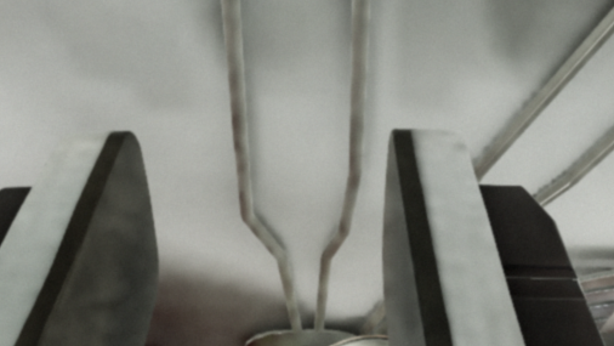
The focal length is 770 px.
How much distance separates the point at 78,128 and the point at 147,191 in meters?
0.026

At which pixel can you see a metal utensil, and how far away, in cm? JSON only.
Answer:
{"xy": [557, 80], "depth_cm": 9.0}

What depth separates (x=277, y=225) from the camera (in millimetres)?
123

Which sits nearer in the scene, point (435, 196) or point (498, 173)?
point (435, 196)

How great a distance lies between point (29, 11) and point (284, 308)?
8.4 centimetres

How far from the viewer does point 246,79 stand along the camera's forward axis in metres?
0.093

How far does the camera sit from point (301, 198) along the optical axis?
117 millimetres

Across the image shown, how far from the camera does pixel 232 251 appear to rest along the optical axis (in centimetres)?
13.1

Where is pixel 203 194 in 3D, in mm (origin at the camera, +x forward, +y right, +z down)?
(116, -15, 3)

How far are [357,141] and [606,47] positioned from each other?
0.032 metres

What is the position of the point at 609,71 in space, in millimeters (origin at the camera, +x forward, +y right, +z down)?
(92, 37, -12)

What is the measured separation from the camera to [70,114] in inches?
3.90

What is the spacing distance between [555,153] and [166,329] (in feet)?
0.293

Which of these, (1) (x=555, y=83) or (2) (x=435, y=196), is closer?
(2) (x=435, y=196)

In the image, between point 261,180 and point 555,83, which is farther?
point 261,180

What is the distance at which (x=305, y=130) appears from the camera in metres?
0.102

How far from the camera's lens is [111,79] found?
9.3 centimetres

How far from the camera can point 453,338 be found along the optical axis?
5.1cm
